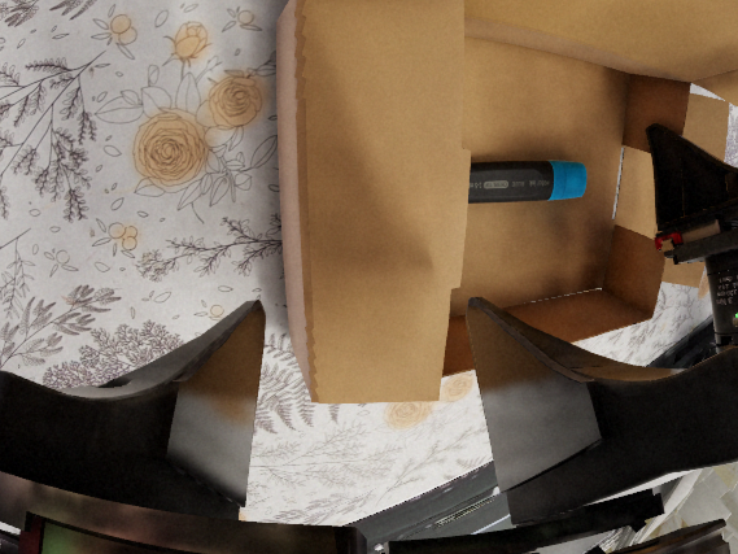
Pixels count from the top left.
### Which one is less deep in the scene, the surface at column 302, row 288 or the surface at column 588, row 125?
Going with the surface at column 302, row 288.

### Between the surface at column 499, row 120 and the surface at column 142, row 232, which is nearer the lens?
I'd say the surface at column 142, row 232.

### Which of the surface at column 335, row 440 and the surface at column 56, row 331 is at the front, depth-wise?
Should be the surface at column 56, row 331.

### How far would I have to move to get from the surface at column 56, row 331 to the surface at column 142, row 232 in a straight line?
Around 0.085 m.

